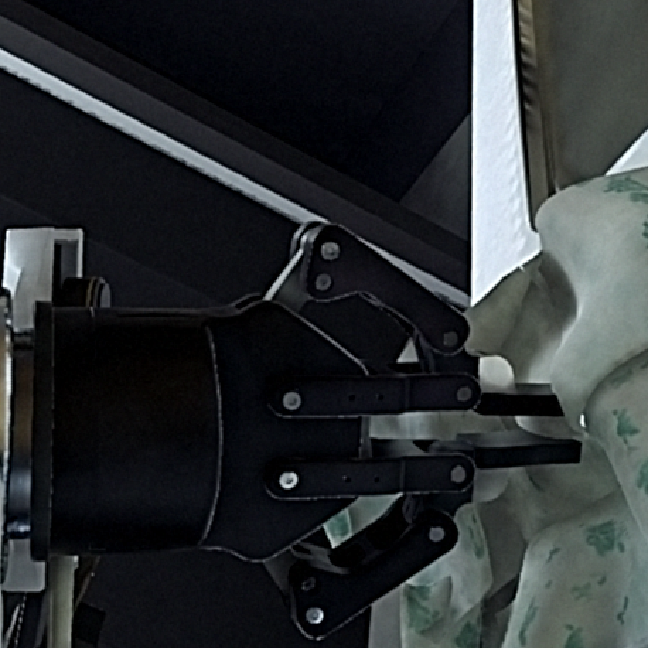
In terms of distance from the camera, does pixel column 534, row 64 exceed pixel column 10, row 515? Yes
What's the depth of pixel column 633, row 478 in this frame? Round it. Approximately 13 inches
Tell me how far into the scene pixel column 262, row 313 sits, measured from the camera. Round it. Approximately 13 inches
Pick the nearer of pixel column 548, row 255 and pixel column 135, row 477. Pixel column 135, row 477
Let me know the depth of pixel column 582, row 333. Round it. Approximately 14 inches
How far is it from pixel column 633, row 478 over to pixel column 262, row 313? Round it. Approximately 5 inches
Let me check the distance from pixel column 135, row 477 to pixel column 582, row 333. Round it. Approximately 6 inches
